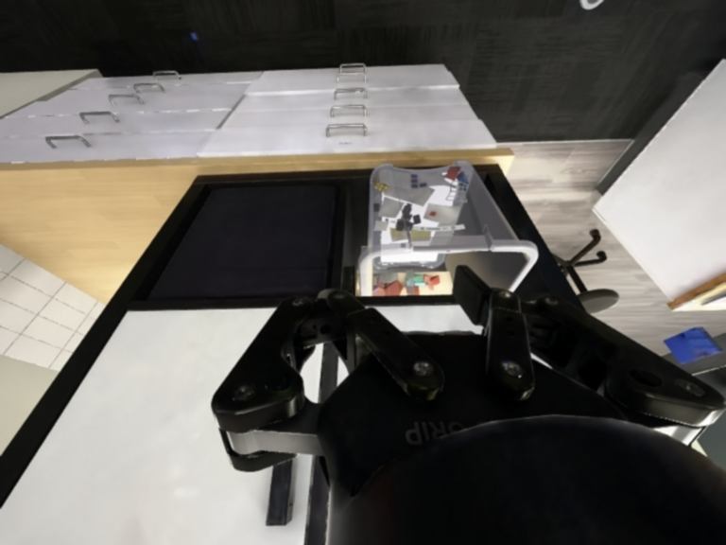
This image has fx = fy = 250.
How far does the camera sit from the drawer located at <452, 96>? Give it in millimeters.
853 mm.
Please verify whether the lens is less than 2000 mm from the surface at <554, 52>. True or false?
True.
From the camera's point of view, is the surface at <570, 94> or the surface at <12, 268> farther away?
The surface at <570, 94>.
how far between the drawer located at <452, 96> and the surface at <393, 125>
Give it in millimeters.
311 mm.
